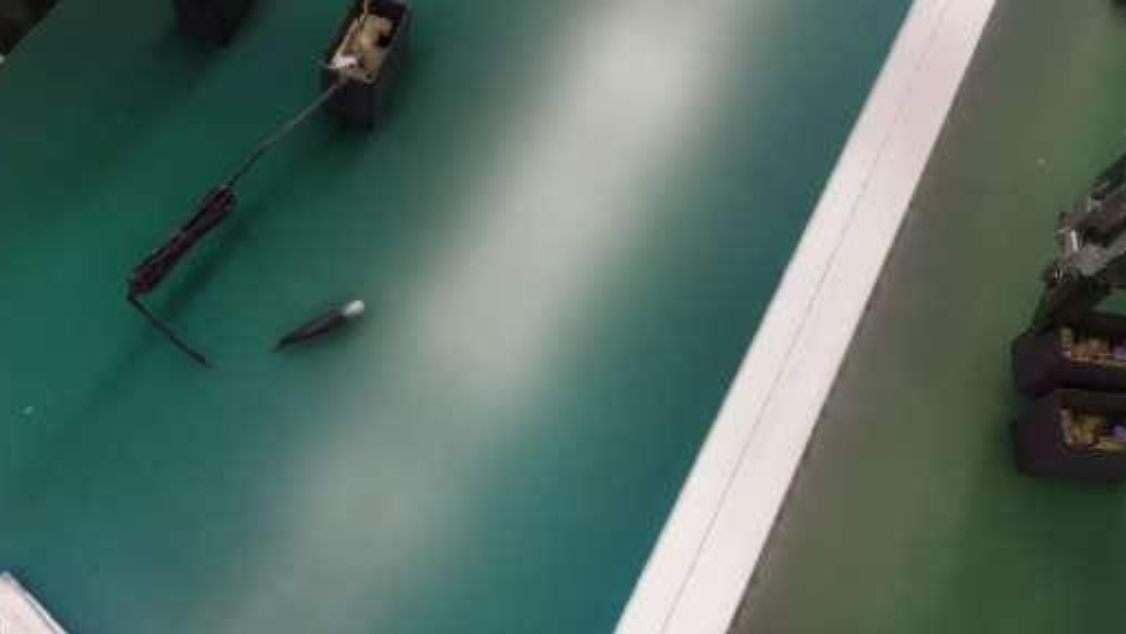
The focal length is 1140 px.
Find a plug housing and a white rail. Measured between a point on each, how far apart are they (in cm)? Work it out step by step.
Plug housing: at (1060, 449), depth ≈ 46.7 cm
White rail: at (826, 319), depth ≈ 50.5 cm
Gap across the image ≈ 10.1 cm
Depth gap = 50.5 - 46.7 = 3.8 cm
Straight-line distance = sqrt(gap across the image^2 + depth gap^2) = sqrt(10.1^2 + 3.8^2) = 10.8 cm
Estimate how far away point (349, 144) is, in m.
0.536
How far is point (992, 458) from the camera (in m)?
0.502
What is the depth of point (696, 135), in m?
0.562
